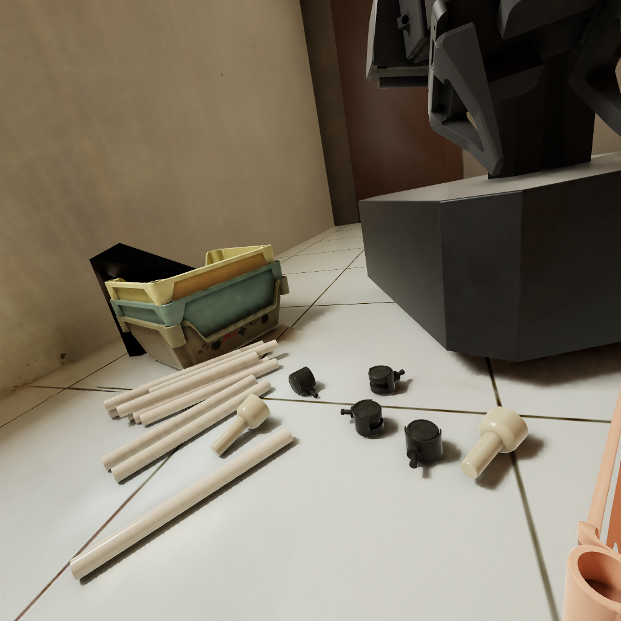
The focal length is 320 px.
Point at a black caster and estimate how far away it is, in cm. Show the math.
Location: (381, 386)
Endpoints: (369, 379), (399, 379)
Apparent span = 399 - 369 = 30 px
True span ~ 4.6 cm
Depth = focal length * true span / apparent span = 320 * 4.6 / 30 = 49.1 cm
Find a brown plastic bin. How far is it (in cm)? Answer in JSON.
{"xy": [159, 344], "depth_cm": 64.8}
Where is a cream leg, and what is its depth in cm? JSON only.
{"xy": [506, 424], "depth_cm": 33.0}
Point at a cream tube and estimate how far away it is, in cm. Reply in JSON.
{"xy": [177, 501], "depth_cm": 34.0}
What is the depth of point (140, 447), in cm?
44.8
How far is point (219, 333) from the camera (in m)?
0.644
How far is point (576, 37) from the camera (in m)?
0.218
